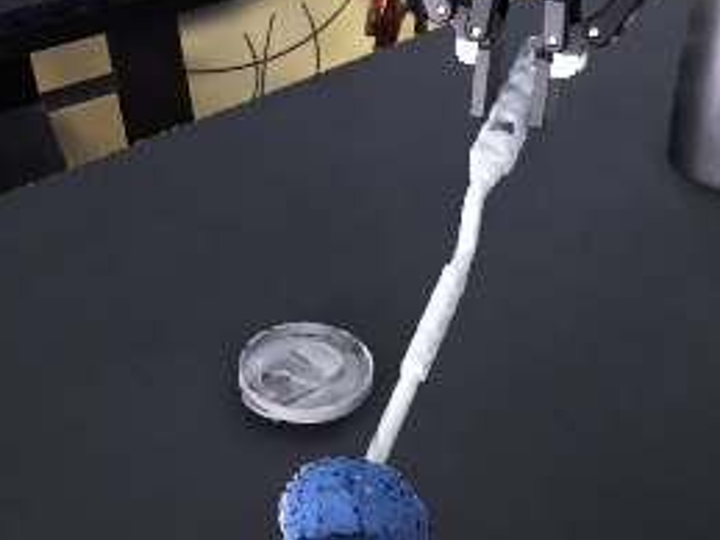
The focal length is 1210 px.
**Question:** Please tell me the depth of the spot at pixel 601,279 as seen from the camera. Use centimeters.
**Answer:** Approx. 85.7 centimetres.

**Question:** Is the tumbler lid at pixel 290,377 nearer to the point the photo was taken from than the spot at pixel 29,68?
**Answer:** Yes.

**Question:** Is the spot at pixel 376,173 nearer to the point the photo was taken from than the spot at pixel 118,427?
**Answer:** No.

**Question:** Need depth of the spot at pixel 526,379 from the camera. Use centimeters.
**Answer:** Approx. 78.7 centimetres.

**Question:** Range to the spot at pixel 549,379, in centimeters?
**Answer:** Approx. 78.6 centimetres.

**Question:** depth from camera for the spot at pixel 62,310
Use centimeters.
**Answer:** Approx. 85.6 centimetres.

